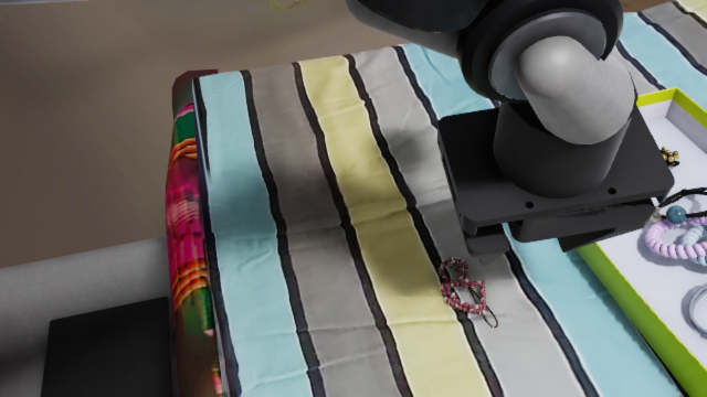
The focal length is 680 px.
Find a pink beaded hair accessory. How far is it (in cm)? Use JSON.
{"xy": [466, 285], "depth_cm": 45.5}
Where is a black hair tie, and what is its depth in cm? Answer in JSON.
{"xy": [681, 215], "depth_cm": 46.7}
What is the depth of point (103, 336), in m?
0.832
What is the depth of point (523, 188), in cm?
32.2
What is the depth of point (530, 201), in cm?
32.0
